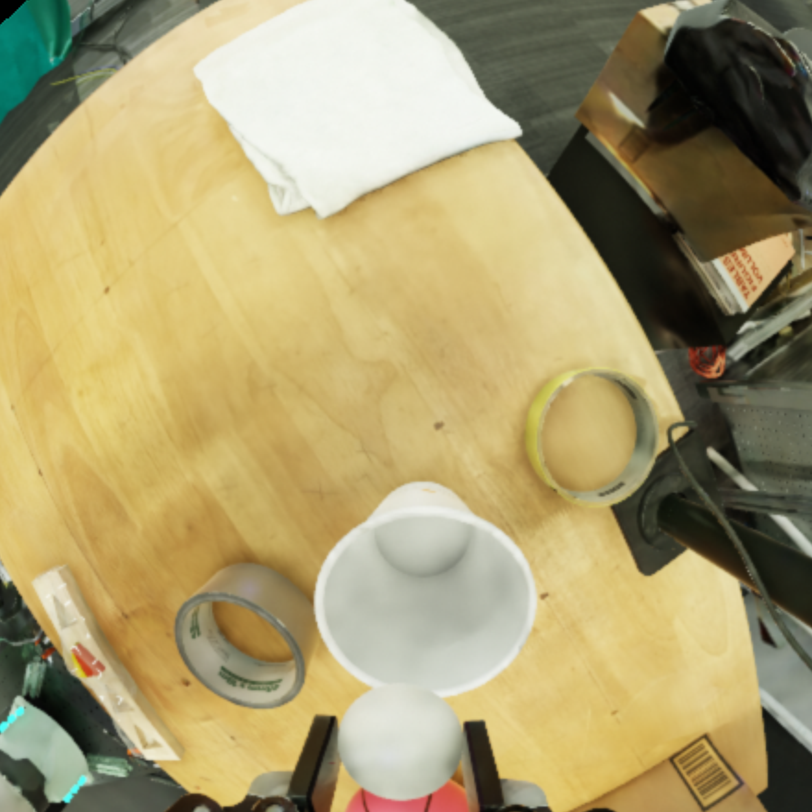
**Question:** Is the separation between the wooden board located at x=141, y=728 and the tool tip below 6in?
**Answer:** No.

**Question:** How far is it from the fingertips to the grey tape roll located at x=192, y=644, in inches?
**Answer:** 7.5in.

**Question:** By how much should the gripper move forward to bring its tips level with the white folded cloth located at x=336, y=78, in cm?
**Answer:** Around 12.5cm to go.

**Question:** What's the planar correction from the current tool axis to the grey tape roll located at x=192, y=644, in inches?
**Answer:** Go 5.9in left and 2.0in down.

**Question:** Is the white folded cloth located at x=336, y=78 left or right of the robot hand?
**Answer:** left

